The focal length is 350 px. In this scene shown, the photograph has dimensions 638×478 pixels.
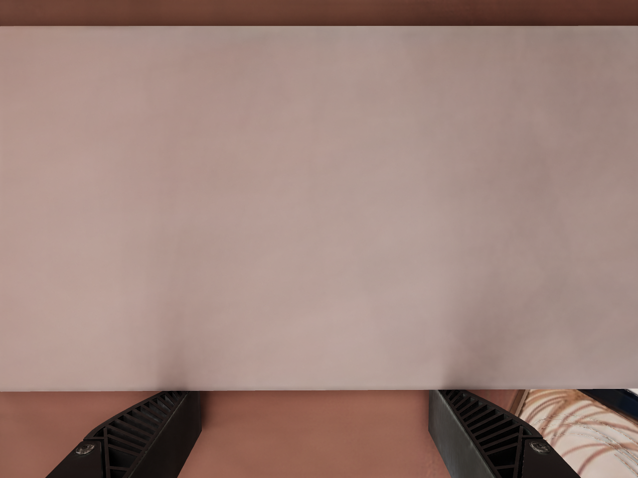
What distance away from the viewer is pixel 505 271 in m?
0.143

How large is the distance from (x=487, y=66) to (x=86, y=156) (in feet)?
0.535

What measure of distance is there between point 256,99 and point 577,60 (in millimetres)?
128

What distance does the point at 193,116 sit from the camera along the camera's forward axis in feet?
0.454

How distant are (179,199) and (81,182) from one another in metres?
0.039

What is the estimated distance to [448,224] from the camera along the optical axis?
0.141 metres

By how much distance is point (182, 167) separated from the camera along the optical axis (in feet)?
0.458

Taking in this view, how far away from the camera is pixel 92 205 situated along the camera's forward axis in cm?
14.0

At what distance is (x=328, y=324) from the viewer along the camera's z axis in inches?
5.66

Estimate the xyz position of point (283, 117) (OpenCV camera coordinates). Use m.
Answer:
(-0.014, -0.048, 0.139)

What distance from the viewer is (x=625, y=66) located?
13.8 centimetres

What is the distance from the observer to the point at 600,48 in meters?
0.137

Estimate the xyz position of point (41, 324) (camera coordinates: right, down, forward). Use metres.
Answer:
(-0.114, 0.035, 0.143)

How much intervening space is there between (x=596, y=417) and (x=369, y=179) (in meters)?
1.184

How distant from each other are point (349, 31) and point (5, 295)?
17.5 centimetres

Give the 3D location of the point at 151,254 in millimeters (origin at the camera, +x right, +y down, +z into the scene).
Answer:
(-68, 6, 142)

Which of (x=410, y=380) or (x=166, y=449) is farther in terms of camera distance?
(x=410, y=380)

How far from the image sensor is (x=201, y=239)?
0.464ft

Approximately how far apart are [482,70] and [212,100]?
4.24 inches
